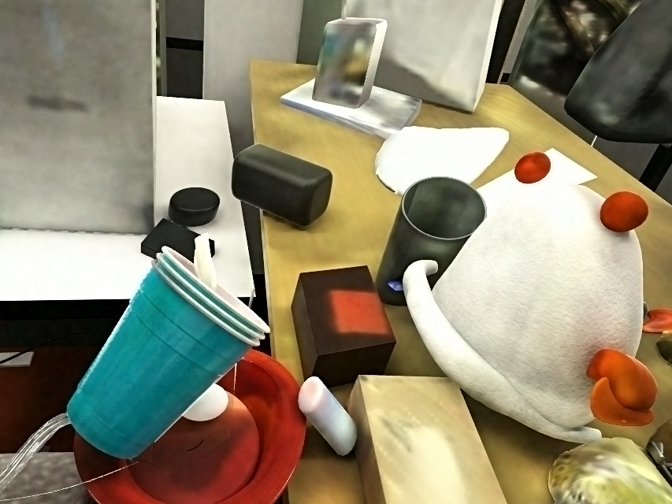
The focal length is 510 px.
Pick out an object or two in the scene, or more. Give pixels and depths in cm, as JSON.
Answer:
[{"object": "dark brown box", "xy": [350, 349], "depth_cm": 45.4}, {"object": "black rounded container", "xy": [263, 170], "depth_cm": 66.5}, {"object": "white plush", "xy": [567, 320], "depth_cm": 39.2}, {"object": "black puck", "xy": [185, 211], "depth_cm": 82.1}, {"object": "blue cup", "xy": [178, 294], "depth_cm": 31.5}]

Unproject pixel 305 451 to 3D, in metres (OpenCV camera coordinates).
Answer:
(-0.025, 0.161, 0.413)

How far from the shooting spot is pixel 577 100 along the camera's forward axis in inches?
49.55

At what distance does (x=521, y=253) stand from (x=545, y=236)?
2.2 centimetres

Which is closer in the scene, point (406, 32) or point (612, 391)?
point (612, 391)

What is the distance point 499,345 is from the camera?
0.429 m

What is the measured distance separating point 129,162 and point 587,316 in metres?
0.613

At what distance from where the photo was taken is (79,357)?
1.286m

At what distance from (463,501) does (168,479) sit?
209mm

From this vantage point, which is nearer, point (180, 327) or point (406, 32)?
point (180, 327)

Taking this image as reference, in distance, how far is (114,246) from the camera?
76.3 centimetres

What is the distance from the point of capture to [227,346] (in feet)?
1.074

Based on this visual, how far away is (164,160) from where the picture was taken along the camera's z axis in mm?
1019

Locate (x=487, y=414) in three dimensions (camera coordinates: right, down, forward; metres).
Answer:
(0.139, 0.150, 0.478)

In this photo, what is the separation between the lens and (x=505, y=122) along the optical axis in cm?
122.1

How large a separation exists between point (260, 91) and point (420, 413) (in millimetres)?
887

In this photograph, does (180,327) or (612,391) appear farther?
(612,391)

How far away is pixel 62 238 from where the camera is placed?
2.491 ft
